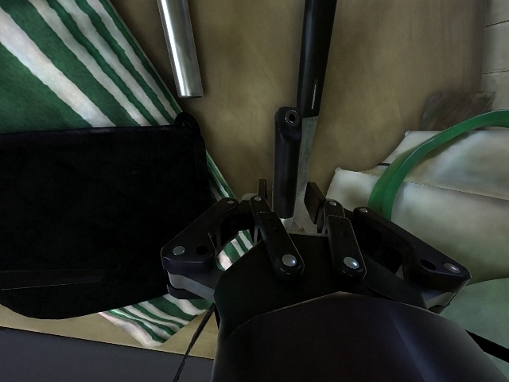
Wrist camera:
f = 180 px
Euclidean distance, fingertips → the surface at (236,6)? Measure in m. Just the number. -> 0.153
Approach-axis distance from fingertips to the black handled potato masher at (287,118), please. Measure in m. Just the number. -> 0.037
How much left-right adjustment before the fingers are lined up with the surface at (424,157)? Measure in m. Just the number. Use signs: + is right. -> 0.191
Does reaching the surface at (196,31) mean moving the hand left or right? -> left
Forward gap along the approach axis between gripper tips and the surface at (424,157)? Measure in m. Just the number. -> 0.085
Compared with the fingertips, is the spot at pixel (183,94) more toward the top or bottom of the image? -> top
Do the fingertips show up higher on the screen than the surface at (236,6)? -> no
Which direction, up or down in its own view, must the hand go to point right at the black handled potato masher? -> up
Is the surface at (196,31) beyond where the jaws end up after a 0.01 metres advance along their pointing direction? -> yes
